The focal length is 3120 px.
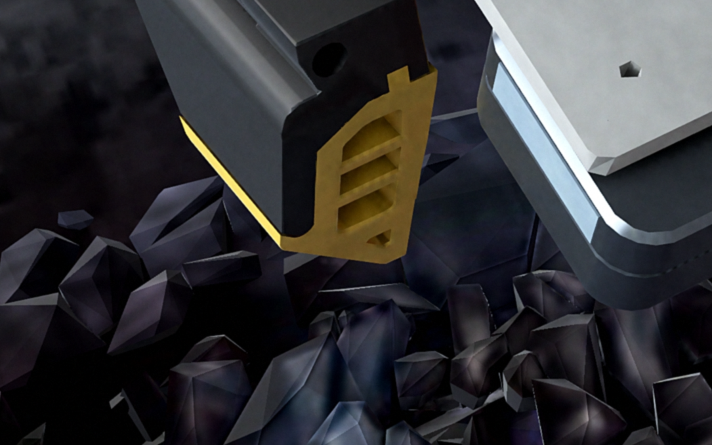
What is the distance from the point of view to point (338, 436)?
608 millimetres

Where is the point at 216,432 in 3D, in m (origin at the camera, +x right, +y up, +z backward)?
(-0.028, -0.043, -0.633)

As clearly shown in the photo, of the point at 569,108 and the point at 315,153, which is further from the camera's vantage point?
the point at 315,153

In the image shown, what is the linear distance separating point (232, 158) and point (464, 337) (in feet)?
0.53

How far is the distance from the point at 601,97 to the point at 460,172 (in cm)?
28.0

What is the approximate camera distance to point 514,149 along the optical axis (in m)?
0.43

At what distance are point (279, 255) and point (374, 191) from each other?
0.599ft

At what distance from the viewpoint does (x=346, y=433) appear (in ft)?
2.00

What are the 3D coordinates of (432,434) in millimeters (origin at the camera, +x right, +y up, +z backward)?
(16, -43, -635)

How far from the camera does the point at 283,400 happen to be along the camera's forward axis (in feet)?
2.06

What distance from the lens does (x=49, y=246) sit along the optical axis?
68.8 centimetres

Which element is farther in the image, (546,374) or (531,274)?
(531,274)

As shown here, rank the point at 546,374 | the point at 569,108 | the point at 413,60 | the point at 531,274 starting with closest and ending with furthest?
the point at 569,108 → the point at 413,60 → the point at 546,374 → the point at 531,274

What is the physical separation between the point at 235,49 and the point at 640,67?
83 mm

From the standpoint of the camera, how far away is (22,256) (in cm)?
68.6

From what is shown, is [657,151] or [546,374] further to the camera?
[546,374]

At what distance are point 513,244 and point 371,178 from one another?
18.4cm

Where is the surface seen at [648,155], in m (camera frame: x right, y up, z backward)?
(0.038, 0.009, -0.409)

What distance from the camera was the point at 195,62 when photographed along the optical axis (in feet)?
1.60

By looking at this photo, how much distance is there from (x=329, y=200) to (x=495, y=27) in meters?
0.08

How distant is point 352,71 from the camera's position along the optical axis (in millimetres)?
460

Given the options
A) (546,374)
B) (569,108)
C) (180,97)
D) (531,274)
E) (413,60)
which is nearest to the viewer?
(569,108)

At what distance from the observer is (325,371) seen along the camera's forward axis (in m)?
0.63
